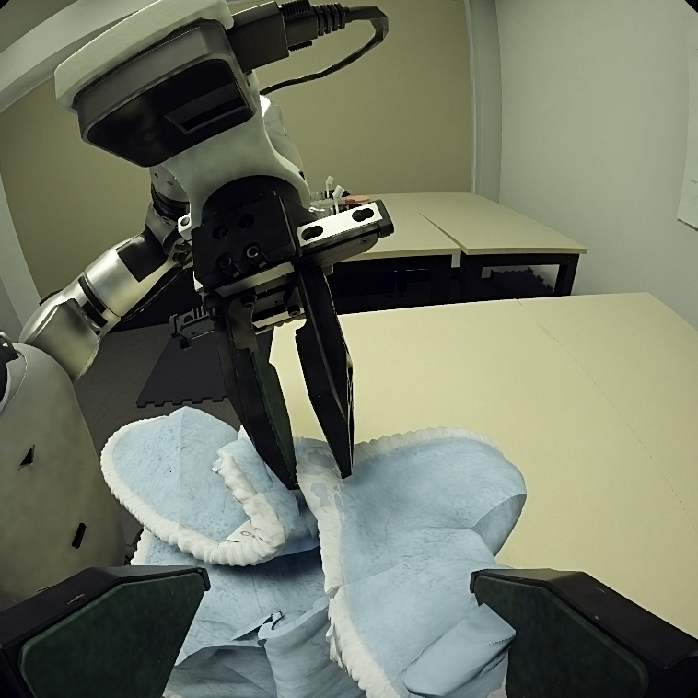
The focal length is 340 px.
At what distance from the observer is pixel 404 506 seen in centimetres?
12.0

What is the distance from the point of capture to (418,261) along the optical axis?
1.15m

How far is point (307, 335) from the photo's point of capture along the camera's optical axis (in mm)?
112

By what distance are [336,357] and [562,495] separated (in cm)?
41.3

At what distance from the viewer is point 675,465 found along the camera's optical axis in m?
0.33

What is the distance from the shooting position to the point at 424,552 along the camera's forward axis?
89 mm

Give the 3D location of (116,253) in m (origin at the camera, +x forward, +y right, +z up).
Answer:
(0.261, -0.225, 0.092)

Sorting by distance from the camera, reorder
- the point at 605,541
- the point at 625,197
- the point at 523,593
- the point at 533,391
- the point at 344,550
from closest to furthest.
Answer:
the point at 523,593
the point at 344,550
the point at 605,541
the point at 533,391
the point at 625,197

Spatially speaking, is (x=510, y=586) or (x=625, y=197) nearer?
(x=510, y=586)

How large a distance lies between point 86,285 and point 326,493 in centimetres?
30.2

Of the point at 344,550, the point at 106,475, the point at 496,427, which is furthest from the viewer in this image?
the point at 496,427

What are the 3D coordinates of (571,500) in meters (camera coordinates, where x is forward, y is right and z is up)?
(0.340, 0.291, -0.197)

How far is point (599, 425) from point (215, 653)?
1.878ft

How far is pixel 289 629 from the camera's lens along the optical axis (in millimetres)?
84

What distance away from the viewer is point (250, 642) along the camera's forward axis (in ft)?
0.28

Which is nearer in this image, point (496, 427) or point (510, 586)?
point (510, 586)

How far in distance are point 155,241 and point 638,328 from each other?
100.5cm

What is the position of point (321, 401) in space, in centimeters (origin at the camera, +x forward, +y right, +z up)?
(10.7, -0.9, -1.7)

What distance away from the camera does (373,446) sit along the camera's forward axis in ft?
0.46

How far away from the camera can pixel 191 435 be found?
16.8cm

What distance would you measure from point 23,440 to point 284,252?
0.25 metres

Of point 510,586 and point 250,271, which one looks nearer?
point 510,586

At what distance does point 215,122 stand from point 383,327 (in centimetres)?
63.7
